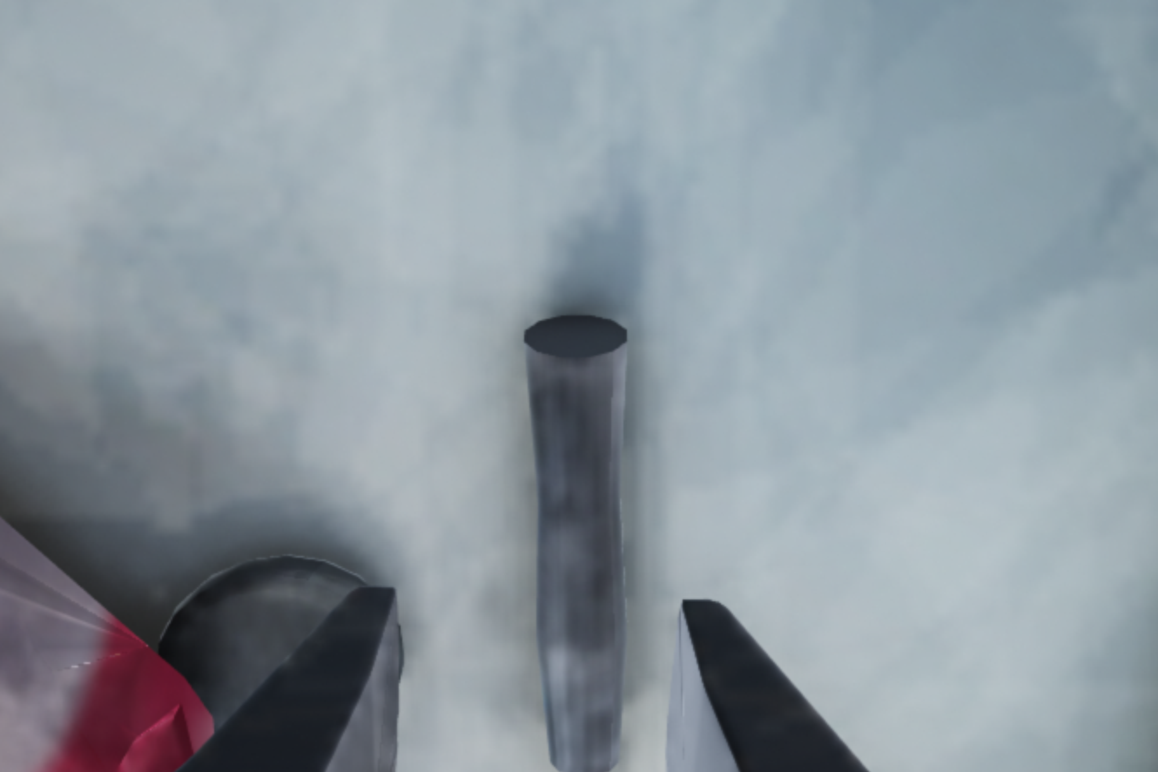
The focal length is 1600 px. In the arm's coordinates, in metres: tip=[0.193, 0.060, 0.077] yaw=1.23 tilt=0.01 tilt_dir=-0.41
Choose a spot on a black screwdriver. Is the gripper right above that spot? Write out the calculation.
Black screwdriver: at (573, 434)
Where the gripper would land: (538, 551)
Gap right in the picture ≈ 0.003 m
Gap up in the picture ≈ 0.013 m
Picture right, in the arm's axes = (cos(yaw), sin(yaw)) = (cos(1.23), sin(1.23)) = (0.334, 0.942)
Picture up, in the arm's axes = (-sin(yaw), cos(yaw)) = (-0.942, 0.334)
Move = gap right × picture right + gap up × picture up = 0.003 × (0.334, 0.942) + 0.013 × (-0.942, 0.334) = (-0.011, 0.007) m
Goal = tip + move = (0.193, 0.060) + (-0.011, 0.007) = (0.182, 0.067) m
Length of the move = √((-0.011)² + 0.007²) = 0.013 m
Lined up (within 0.02 m)? 0.013 < 0.02, so yes
